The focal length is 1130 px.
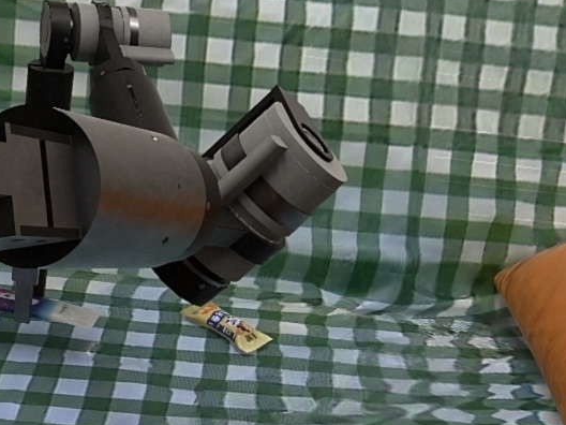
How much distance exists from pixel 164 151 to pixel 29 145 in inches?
4.96

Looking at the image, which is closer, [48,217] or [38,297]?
[48,217]

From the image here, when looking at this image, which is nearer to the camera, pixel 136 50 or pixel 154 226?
pixel 154 226

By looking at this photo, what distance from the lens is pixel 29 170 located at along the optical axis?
54.6 cm

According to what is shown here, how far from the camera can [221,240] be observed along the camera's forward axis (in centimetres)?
78.4

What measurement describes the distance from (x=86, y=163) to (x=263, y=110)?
11.44 inches

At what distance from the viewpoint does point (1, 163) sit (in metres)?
0.525

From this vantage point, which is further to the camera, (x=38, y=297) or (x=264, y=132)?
(x=38, y=297)

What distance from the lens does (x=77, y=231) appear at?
57.9 centimetres

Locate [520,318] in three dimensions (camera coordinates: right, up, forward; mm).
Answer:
(277, -123, 1309)

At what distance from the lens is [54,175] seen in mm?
565

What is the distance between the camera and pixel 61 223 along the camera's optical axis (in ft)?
1.855

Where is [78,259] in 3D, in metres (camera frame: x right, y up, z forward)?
(-0.107, -0.025, 0.601)

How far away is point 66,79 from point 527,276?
59.7 cm

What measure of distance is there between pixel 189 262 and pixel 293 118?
0.128 m

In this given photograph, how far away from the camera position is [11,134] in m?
0.536

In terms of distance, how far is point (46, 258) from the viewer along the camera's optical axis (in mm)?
588
